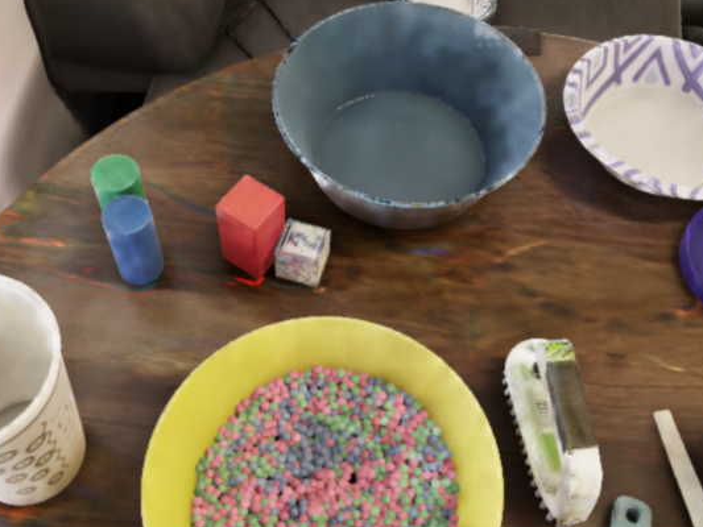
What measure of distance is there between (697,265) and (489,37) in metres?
0.21

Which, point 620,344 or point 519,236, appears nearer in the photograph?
point 620,344

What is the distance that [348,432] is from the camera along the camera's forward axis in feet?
1.53

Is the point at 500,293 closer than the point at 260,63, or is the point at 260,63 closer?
the point at 500,293

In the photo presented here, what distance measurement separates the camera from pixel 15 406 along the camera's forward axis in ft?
1.63

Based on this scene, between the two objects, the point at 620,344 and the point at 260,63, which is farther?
the point at 260,63

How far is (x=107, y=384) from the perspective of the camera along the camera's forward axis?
51.0cm

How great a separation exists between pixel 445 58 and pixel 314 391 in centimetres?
27.1

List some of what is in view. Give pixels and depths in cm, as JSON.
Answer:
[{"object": "yellow bowl", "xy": [213, 397], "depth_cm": 46.0}, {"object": "large blue-grey bowl", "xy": [455, 116], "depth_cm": 62.9}, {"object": "patterned paper bowl", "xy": [697, 142], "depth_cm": 63.0}]

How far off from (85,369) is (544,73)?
0.40 metres

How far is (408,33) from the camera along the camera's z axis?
0.61 m

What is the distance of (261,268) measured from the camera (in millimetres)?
545

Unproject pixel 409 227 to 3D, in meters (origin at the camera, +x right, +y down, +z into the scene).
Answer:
(0.038, -0.024, 0.569)

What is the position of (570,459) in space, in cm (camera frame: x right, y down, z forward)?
(11.1, 9.9, 43.5)

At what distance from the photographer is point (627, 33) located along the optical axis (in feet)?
5.30

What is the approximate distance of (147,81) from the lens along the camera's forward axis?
5.004ft

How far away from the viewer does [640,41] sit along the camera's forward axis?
0.63 metres

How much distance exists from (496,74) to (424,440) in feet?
0.88
